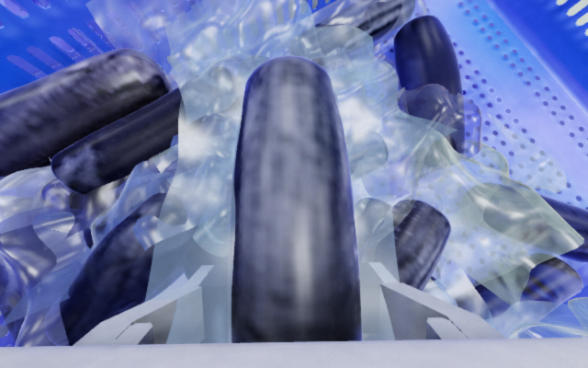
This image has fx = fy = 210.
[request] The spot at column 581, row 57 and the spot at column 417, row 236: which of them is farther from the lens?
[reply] The spot at column 581, row 57 is further.
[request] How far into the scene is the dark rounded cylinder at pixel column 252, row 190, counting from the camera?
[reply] It's 63 mm away.
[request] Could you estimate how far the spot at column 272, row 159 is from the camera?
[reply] Maybe 63 mm.
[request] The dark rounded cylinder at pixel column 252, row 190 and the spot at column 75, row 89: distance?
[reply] Roughly 159 mm in a straight line.
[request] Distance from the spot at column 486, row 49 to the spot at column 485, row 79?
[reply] About 40 mm, straight-line.
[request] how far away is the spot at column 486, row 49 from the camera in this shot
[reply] 239 mm, roughly.
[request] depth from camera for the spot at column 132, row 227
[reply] Its depth is about 118 mm.
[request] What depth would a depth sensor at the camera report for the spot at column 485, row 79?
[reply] Somewhere near 232 mm.
